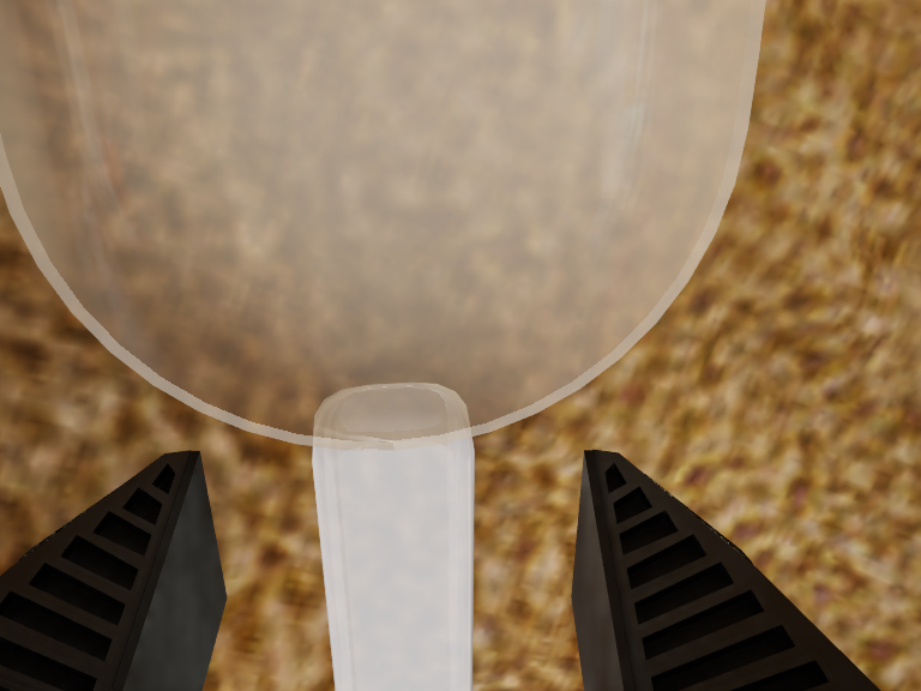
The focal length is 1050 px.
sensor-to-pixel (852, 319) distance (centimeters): 16.9
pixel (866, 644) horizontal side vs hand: right
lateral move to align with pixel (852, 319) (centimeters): right by 7.2
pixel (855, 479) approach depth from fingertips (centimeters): 3.2
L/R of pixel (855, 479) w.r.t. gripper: right
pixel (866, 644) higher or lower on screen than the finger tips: lower
